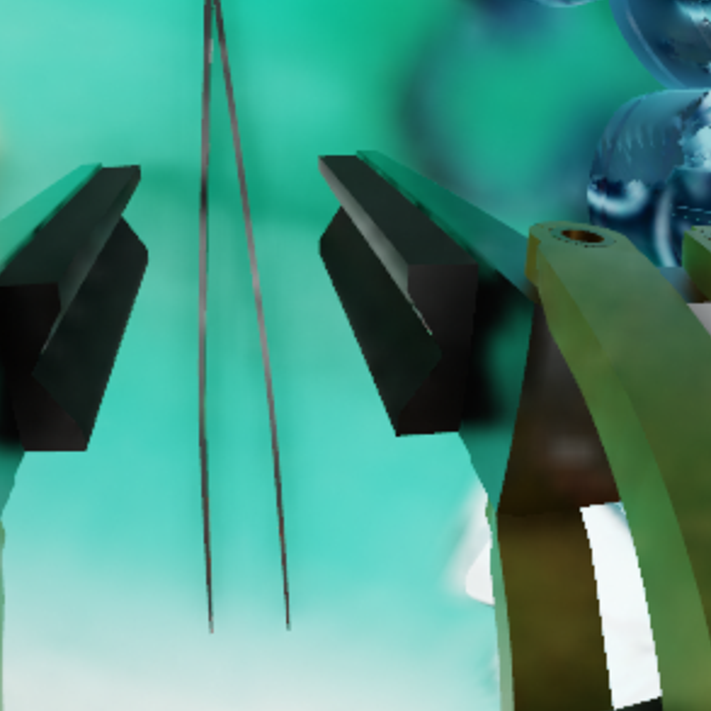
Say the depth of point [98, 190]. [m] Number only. 0.097
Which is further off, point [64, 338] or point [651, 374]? point [64, 338]
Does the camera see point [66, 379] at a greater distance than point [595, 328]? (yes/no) yes
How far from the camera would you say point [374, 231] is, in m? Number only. 0.079
